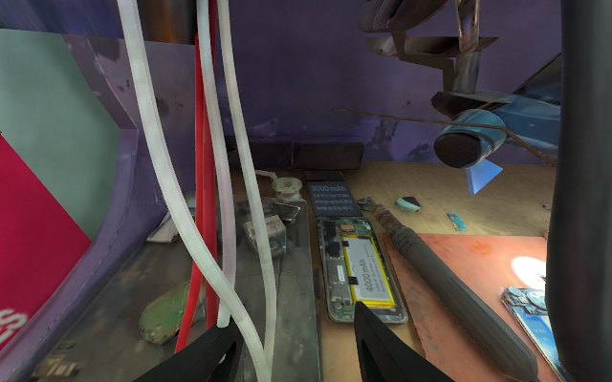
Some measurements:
Question: Which is farther out, the dark brown box at [320, 149] or the dark grey tool handle at [406, 244]?
Answer: dark brown box

Question: Under 10 cm from the camera, pixel [162, 313]? Write 1 for yes and 0 for no.
Answer: 0

Question: In this image, is pixel [491, 238] over 12 cm away from the camera? Write 1 for yes and 0 for no.
Answer: 1

Question: Which one's nearer, pixel [262, 300] or the opened phone at [356, 267]?
Answer: pixel [262, 300]

